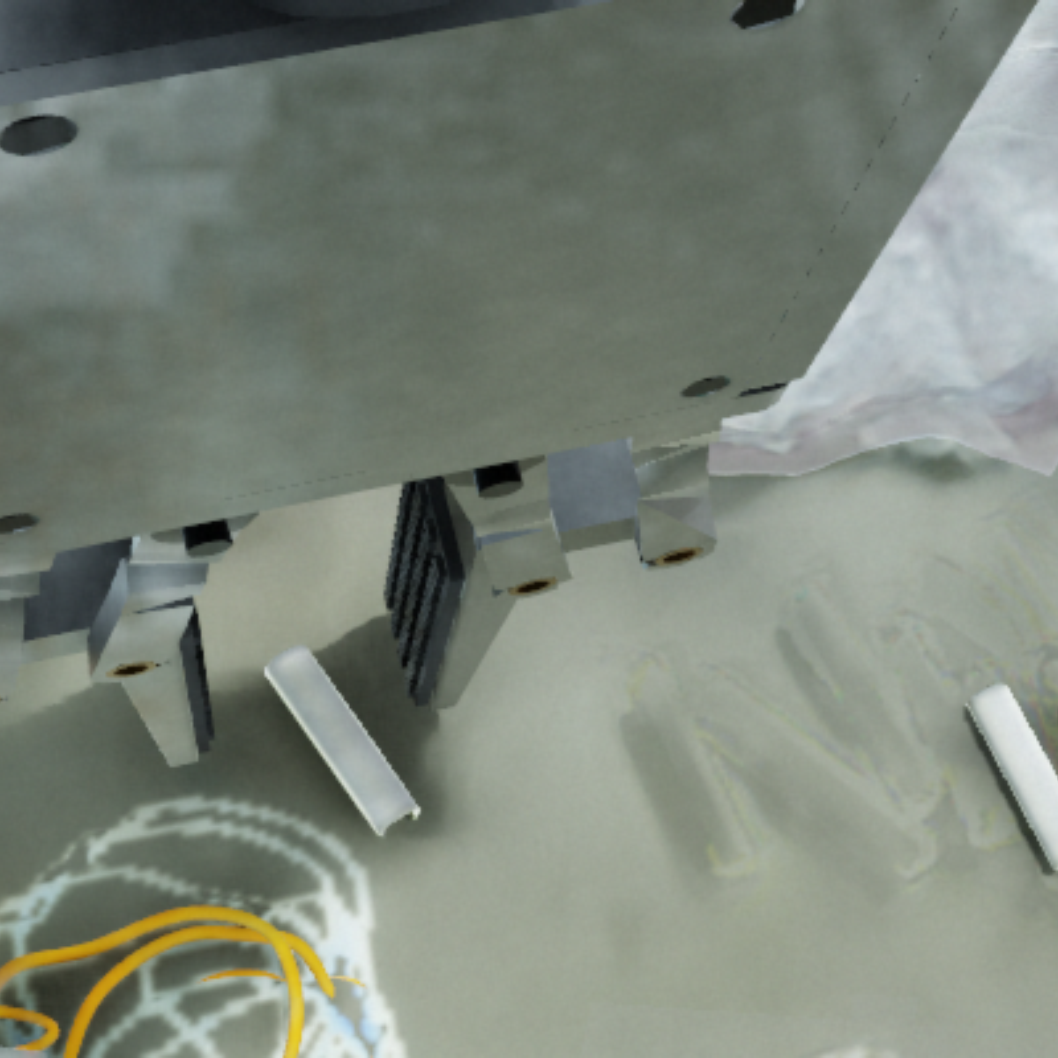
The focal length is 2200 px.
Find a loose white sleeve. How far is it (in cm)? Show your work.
Pixel: (347, 736)
Edges: (280, 653), (397, 819)
Apparent span = √((397 − 280)² + (819 − 653)²) = 203 px
True span ≈ 3.4 cm
Depth = focal length × true span / apparent span = 2200 × 3.4 / 203 = 36.8 cm
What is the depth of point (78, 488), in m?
0.180
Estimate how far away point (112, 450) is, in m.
0.173
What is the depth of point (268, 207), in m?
0.138
